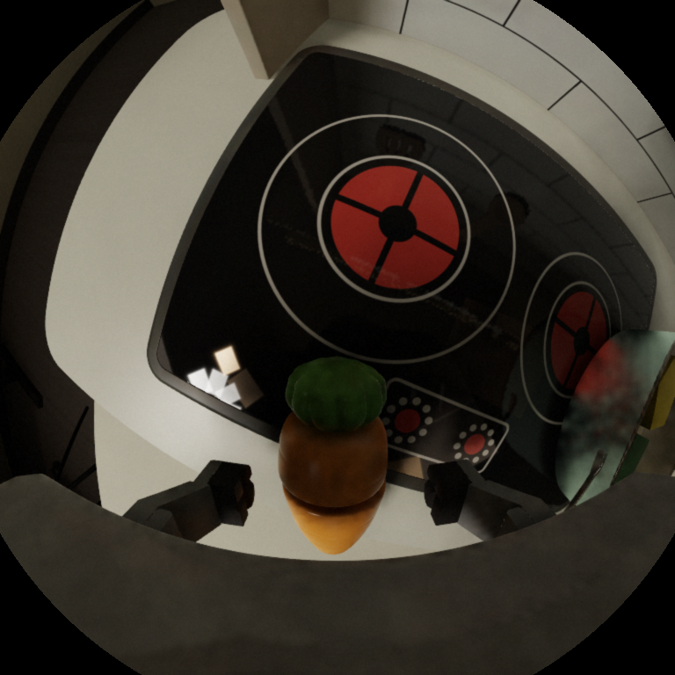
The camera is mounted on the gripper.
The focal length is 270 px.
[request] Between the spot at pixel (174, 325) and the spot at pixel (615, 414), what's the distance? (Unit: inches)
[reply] around 7.6 in
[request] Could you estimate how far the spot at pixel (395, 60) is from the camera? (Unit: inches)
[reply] around 3.3 in
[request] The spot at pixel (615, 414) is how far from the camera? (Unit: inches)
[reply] around 2.5 in
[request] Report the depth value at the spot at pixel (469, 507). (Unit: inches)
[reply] around 2.6 in
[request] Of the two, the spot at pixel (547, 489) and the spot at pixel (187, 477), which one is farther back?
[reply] the spot at pixel (187, 477)
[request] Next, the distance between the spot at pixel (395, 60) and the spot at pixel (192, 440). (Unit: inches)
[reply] around 8.7 in
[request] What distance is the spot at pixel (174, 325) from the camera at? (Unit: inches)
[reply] around 4.0 in
